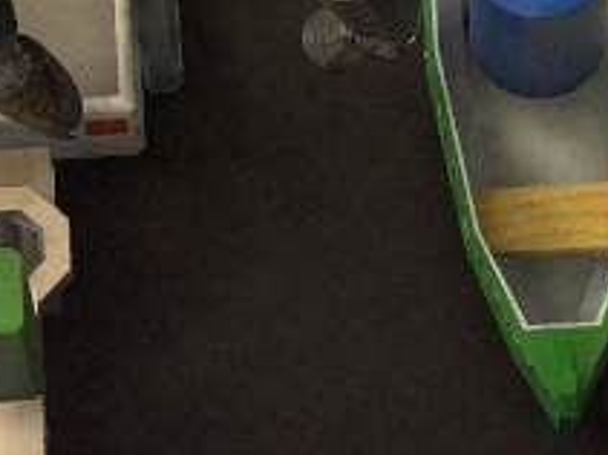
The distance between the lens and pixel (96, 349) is 142cm.
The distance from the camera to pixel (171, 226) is 143cm.
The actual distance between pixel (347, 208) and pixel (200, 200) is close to 4cm.
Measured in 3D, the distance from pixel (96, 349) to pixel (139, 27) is 8cm.
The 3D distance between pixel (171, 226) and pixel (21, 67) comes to 11cm.
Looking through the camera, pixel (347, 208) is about 143cm away.
